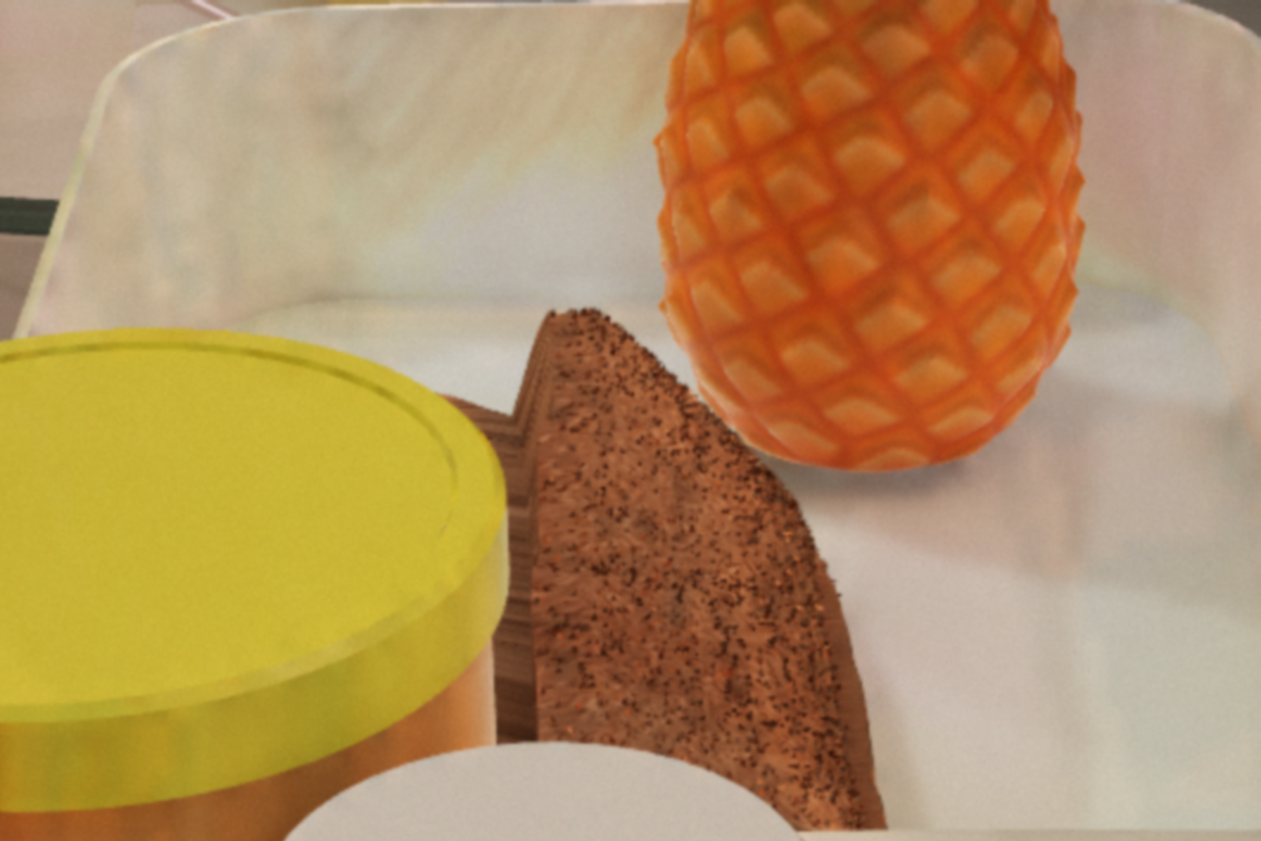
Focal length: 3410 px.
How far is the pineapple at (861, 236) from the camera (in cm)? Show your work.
Real size ≈ 8.7 cm
Edge pixels: (660, 236), (1082, 236)
Size in the image = 1082 - 660 = 422 px
Depth = focal length × real size / size in the image = 3410 × 8.7 / 422 = 70.3 cm
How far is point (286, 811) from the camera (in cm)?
27.0
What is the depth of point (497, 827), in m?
0.245
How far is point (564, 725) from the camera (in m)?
0.541
